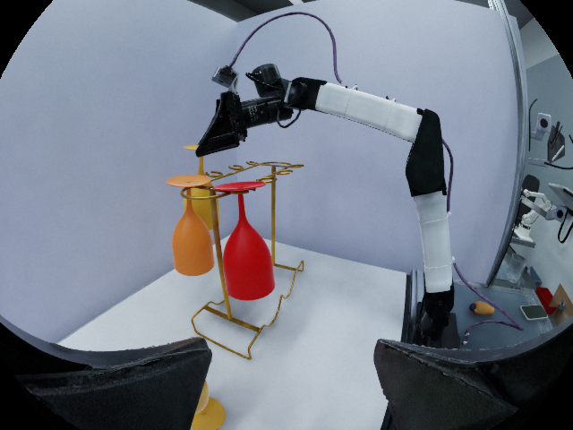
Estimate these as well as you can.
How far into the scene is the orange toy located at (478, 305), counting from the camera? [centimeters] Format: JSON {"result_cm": 40.3}
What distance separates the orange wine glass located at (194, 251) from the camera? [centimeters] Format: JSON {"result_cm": 34.4}
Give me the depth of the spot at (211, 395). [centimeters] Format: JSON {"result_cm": 28.7}
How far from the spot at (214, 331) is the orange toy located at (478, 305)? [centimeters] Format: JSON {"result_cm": 70.0}
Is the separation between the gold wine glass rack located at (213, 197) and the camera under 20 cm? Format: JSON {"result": false}
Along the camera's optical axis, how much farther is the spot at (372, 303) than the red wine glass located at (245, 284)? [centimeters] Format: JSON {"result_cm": 22.4}
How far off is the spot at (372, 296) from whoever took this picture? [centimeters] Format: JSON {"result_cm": 54.9}
